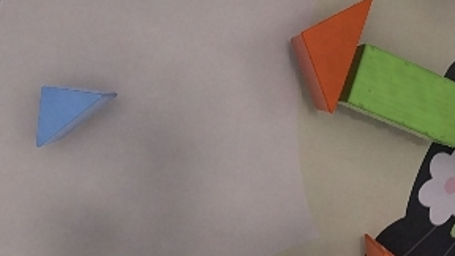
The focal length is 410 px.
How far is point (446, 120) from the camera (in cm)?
17.2
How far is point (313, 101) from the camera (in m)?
0.195
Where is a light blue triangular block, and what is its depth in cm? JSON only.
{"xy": [60, 101], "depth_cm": 16.3}
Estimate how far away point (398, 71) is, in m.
0.171
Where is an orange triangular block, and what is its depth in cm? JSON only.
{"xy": [338, 33], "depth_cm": 16.9}
